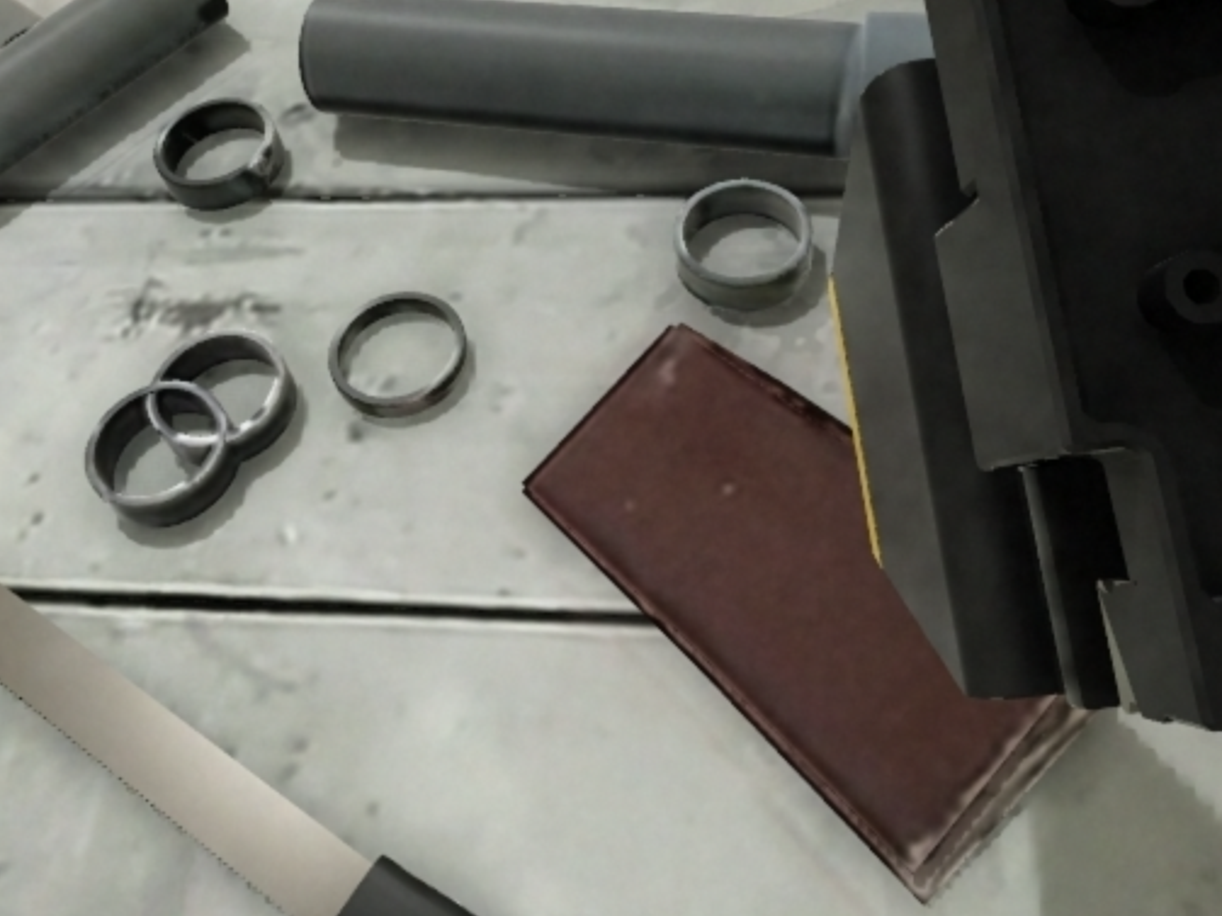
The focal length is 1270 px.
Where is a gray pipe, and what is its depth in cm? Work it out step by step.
Pixel: (744, 64)
Opposite edges: (613, 137), (618, 7)
Size in pixels = √((618 - 613)² + (137 - 7)²) = 130 px
Physical size ≈ 2.9 cm
Distance from the camera = focal length × physical size / size in pixels = 1270 × 2.9 / 130 = 28.3 cm
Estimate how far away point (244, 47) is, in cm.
33.6
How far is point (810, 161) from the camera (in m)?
0.287
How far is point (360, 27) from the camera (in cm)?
29.0
